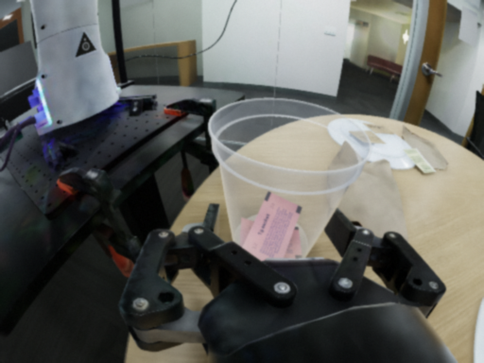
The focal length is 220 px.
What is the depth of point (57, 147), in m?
0.216
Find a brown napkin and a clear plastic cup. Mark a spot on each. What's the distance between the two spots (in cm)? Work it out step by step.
Brown napkin: pixel (440, 162), depth: about 30.6 cm
Clear plastic cup: pixel (282, 151), depth: about 17.2 cm
Gap across the image: about 37.0 cm
Depth gap = 30.6 - 17.2 = 13.4 cm
Total distance = sqrt(gap across the image^2 + depth gap^2) = sqrt(37.0^2 + 13.4^2) = 39.4 cm
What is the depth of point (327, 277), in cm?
8.2
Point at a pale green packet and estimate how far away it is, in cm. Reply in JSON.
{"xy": [417, 158], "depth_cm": 29.9}
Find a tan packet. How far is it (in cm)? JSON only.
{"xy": [374, 129], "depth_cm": 36.6}
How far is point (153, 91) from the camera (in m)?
0.509
